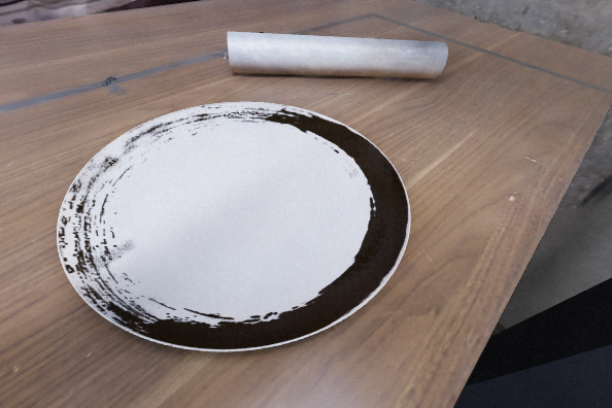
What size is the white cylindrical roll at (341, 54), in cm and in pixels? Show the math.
Real size: about 30.3 cm
Endpoints: (227, 51), (447, 58)
Apparent size = sqrt((447 - 227)^2 + (58 - 51)^2) = 220 px
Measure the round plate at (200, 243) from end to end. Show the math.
Real size: about 24.9 cm
Endpoints: (56, 226), (410, 226)
Apparent size = 410 - 56 = 354 px
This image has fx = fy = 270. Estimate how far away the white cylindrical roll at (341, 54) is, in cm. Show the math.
Depth = focal length * real size / apparent size = 270 * 30.3 / 220 = 37.2 cm
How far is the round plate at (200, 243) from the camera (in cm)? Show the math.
Depth = focal length * real size / apparent size = 270 * 24.9 / 354 = 19.0 cm
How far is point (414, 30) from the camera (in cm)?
56.4
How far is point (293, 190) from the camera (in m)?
0.234
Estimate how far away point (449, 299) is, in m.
0.183
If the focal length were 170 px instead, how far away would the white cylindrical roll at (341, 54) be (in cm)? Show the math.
Depth = focal length * real size / apparent size = 170 * 30.3 / 220 = 23.4 cm
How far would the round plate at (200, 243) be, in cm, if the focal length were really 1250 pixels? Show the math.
Depth = focal length * real size / apparent size = 1250 * 24.9 / 354 = 87.9 cm
